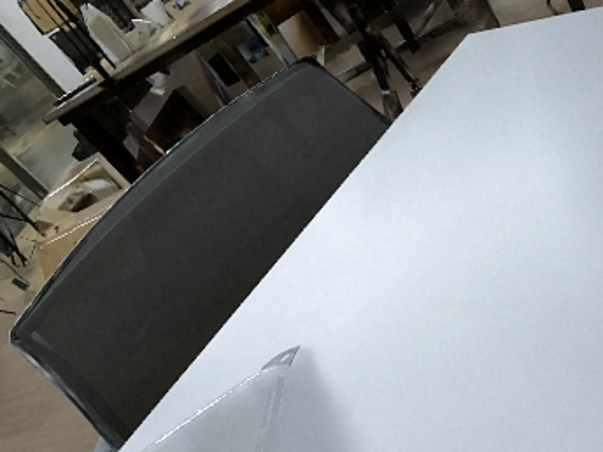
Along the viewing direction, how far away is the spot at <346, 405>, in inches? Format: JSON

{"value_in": 16.3}

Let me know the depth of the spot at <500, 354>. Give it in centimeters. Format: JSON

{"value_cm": 36.5}

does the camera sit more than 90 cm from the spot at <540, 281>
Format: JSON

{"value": false}

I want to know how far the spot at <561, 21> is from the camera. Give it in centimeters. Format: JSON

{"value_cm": 62.1}

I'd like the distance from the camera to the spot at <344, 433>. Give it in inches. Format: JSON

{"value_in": 15.7}

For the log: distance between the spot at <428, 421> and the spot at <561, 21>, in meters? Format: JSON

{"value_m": 0.465}

